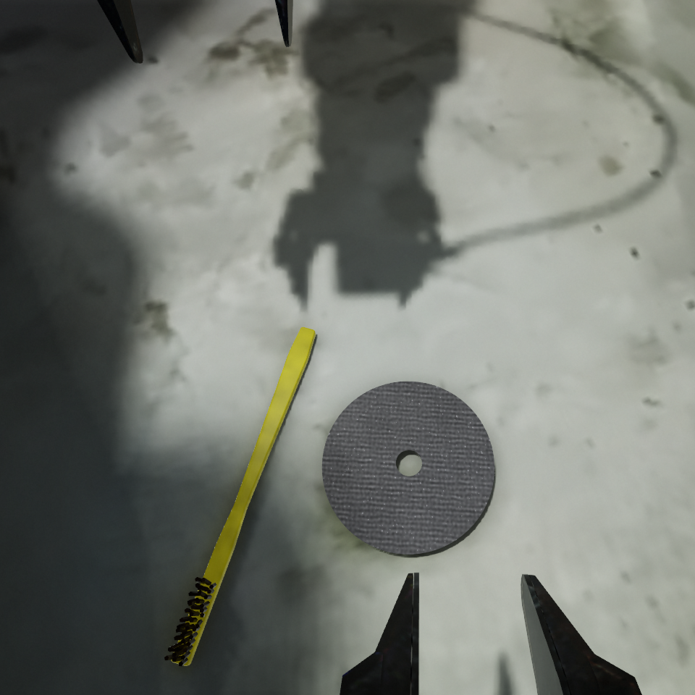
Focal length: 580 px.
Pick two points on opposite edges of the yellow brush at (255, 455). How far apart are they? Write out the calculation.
Physical size ≈ 20.2 cm
Opposite edges: (176, 663), (305, 328)
Size in the image = √((305 - 176)² + (663 - 328)²) = 359 px
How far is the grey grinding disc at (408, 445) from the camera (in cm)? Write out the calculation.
Physical size ≈ 10.4 cm
Opposite edges: (408, 381), (408, 554)
Size in the image = 554 - 381 = 173 px
Depth = focal length · physical size / size in the image = 580 · 10.4 / 173 = 34.9 cm
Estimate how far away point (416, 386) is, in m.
0.373
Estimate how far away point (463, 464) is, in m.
0.356
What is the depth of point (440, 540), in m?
0.339
